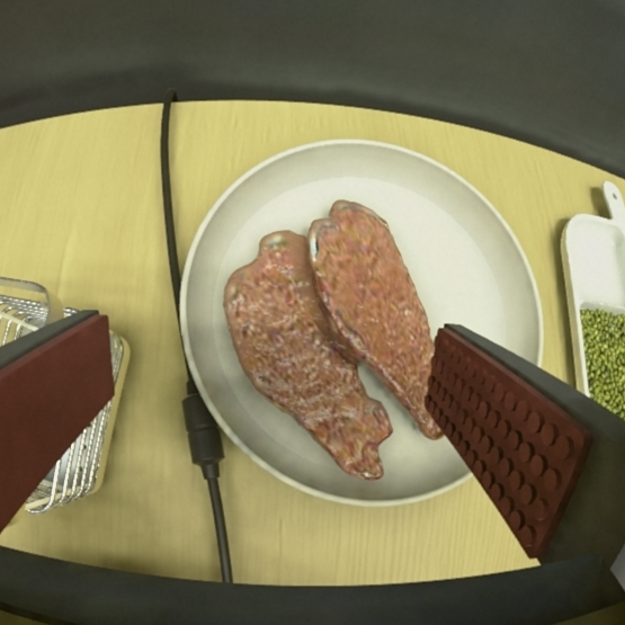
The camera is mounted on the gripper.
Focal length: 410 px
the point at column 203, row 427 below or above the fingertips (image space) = Below.
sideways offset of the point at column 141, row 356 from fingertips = 7.6 cm to the left.
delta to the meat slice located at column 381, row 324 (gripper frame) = 5.9 cm to the right, 1.8 cm down and 10.8 cm forward.
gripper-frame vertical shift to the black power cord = 7.1 cm down.
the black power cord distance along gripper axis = 7.1 cm.
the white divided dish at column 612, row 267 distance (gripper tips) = 32.5 cm.
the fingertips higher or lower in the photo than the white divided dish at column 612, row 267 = Lower.
